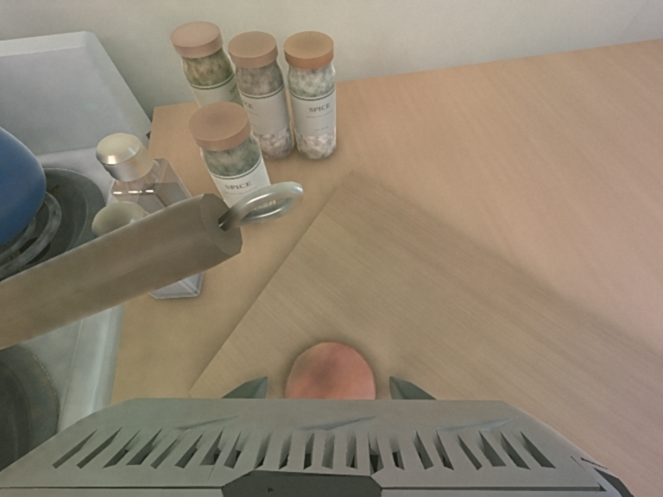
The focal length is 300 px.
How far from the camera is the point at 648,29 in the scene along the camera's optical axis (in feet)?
1.493

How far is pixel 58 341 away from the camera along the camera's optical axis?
25.4 cm

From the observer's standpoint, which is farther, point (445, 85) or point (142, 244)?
point (445, 85)

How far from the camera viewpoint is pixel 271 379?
20.9 centimetres

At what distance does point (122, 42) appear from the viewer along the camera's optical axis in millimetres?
342

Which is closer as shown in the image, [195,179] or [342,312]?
[342,312]

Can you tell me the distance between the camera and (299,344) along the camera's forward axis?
22.0 cm

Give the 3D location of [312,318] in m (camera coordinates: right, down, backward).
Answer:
(-0.015, 0.055, -0.230)

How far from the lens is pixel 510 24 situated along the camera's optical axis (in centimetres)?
40.9

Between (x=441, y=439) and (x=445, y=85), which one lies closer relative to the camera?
(x=441, y=439)

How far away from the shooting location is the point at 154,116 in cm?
40.1

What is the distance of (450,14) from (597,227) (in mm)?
316

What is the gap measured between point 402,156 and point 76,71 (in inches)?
14.24

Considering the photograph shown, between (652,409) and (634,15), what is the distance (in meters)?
0.555

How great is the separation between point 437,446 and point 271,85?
1.016ft

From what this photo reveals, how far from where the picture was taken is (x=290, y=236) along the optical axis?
30.3cm

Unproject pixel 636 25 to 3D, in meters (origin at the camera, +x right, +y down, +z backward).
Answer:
(0.460, -0.337, -0.445)
